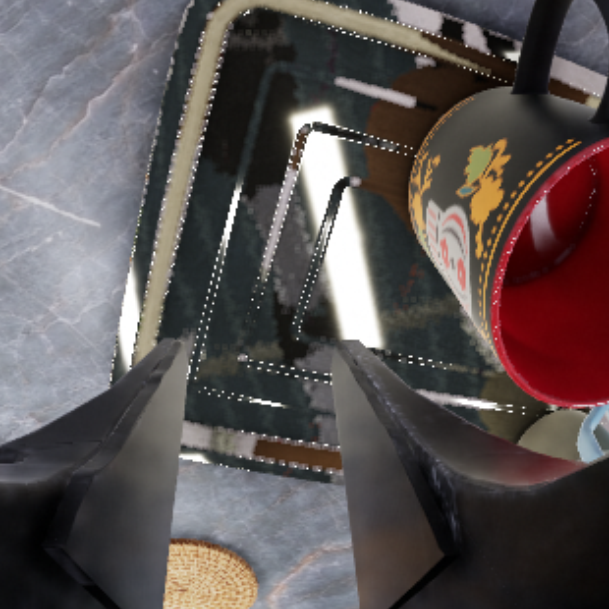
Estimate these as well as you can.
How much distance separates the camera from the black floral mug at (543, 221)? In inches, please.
11.5 in
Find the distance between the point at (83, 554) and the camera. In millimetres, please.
63 mm
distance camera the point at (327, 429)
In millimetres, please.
350 mm
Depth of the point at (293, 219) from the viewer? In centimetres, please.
29.3 cm
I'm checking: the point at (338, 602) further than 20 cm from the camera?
Yes
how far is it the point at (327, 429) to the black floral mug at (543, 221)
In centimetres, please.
16.4 cm
